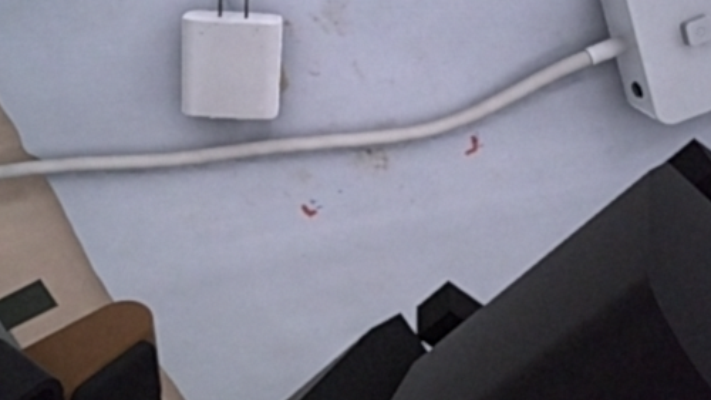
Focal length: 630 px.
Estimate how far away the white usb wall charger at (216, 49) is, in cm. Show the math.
True size ~ 4.6 cm
Edges: (182, 48), (279, 52)
Size in the image = sqrt((279 - 182)**2 + (52 - 48)**2) = 97 px
Distance from the camera = focal length * true size / size in the image = 630 * 4.6 / 97 = 29.9 cm
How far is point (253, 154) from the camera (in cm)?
33.7
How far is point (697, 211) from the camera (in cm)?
3.7
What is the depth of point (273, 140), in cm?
33.8
